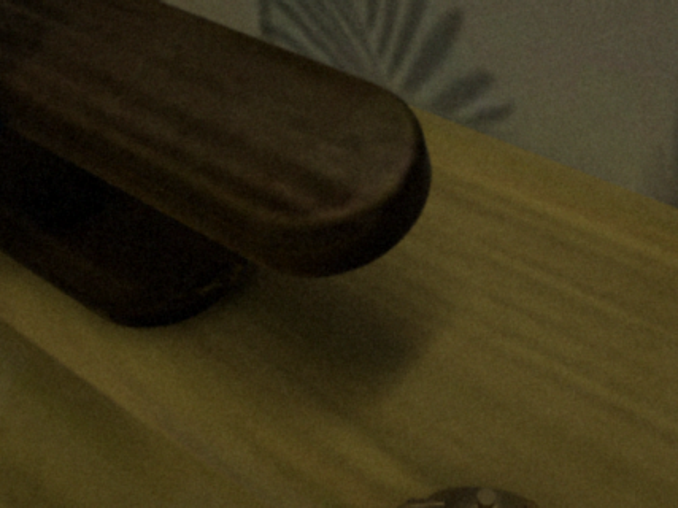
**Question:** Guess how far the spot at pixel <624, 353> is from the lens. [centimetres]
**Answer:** 25.1

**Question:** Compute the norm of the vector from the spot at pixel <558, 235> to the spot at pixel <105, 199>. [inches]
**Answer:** 5.7

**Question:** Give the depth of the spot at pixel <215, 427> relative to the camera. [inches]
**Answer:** 9.3

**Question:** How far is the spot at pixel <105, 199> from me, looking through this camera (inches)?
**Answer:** 11.9

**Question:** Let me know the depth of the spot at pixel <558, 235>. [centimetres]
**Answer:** 29.0

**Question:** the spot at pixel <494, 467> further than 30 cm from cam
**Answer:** no

